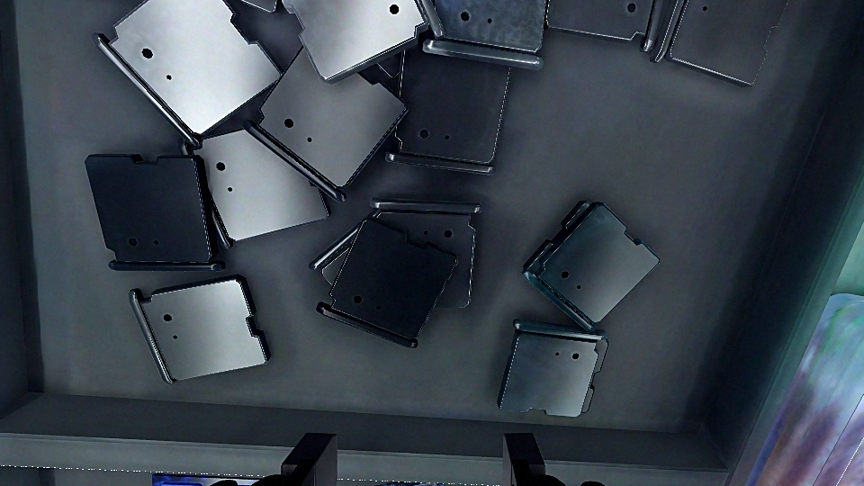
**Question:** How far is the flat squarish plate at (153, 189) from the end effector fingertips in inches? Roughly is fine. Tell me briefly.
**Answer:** Around 5in, I'd say.

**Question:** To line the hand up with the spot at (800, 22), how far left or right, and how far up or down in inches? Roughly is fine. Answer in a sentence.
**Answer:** I'd say 5in right and 6in up.

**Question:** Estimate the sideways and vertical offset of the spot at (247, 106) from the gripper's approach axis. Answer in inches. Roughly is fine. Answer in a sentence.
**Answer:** Move the gripper 2in left and 4in up.

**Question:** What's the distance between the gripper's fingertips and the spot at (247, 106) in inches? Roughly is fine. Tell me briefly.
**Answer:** Around 5in, I'd say.

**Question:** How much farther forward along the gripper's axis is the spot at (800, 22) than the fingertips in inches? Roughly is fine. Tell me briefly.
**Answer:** Still 2in.

